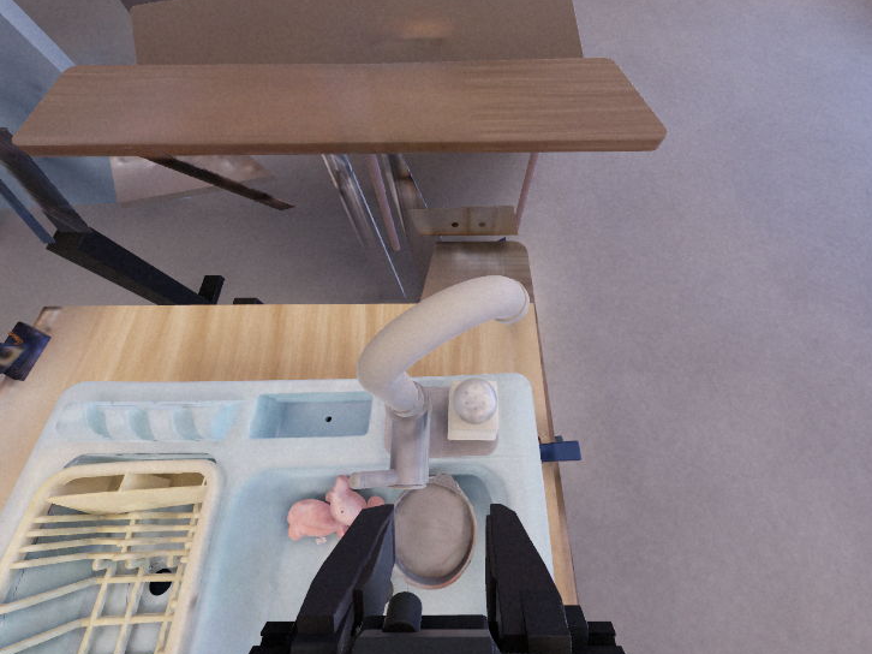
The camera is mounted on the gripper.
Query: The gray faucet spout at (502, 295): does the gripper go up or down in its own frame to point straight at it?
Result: up
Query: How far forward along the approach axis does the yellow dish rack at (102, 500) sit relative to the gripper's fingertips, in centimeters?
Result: about 10.1 cm
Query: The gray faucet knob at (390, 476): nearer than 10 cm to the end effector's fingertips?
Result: yes
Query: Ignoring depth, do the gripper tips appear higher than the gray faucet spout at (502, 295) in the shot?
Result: no
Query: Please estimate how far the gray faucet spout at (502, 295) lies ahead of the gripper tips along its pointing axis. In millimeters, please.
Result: about 12 mm
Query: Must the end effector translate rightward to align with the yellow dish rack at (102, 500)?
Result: no
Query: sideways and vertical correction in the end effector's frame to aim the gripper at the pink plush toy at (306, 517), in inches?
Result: left: 4.7 in, then down: 3.6 in
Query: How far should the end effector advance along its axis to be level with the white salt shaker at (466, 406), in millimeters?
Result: about 51 mm
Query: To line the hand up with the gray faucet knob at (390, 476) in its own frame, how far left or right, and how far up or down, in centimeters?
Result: left: 3.3 cm, then down: 1.3 cm
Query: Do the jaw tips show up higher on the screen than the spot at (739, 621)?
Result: yes
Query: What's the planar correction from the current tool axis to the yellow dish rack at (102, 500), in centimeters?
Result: left: 25.6 cm, then down: 5.8 cm
